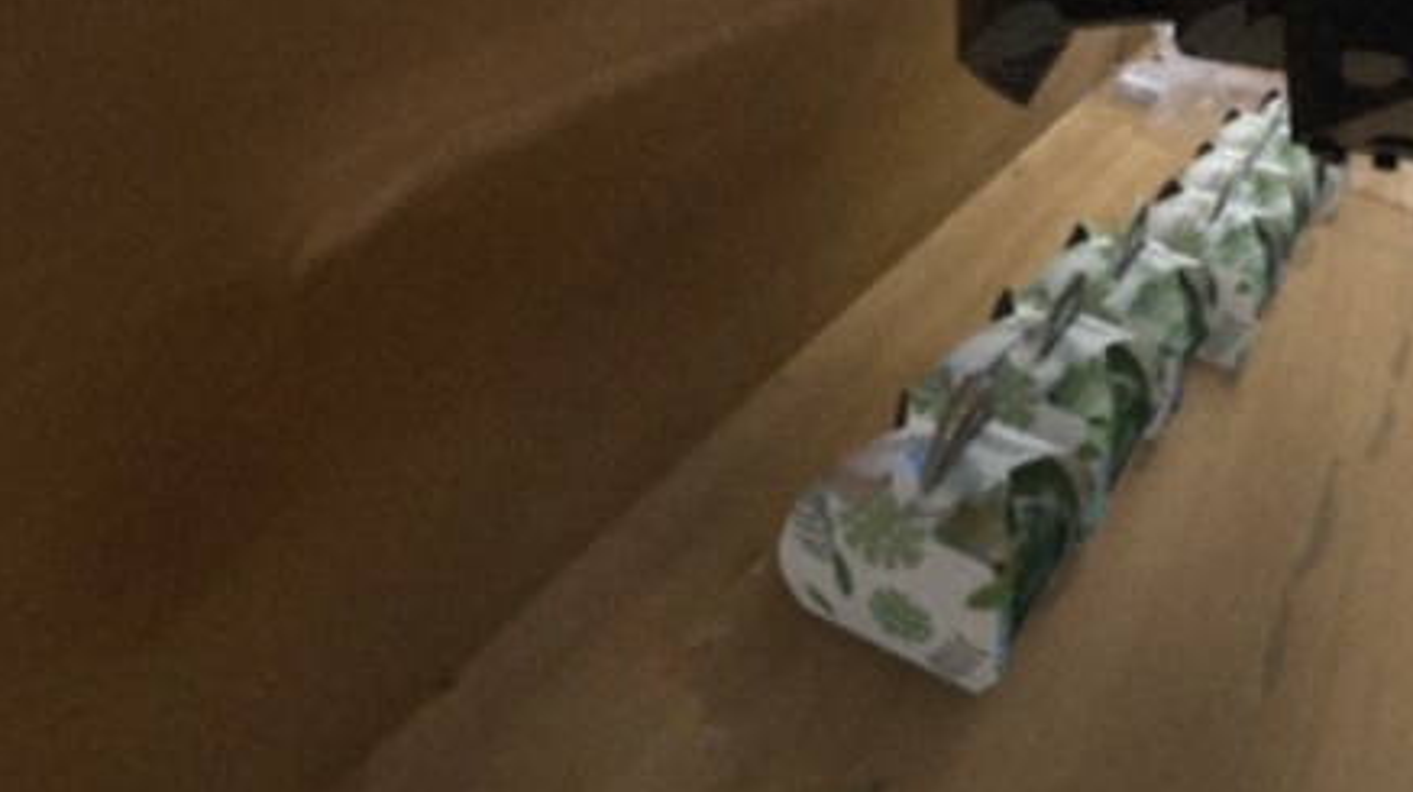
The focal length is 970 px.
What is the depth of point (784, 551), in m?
0.275
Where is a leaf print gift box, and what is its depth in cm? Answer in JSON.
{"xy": [949, 557], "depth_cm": 24.7}
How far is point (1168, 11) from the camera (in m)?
0.221
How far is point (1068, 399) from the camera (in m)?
0.293
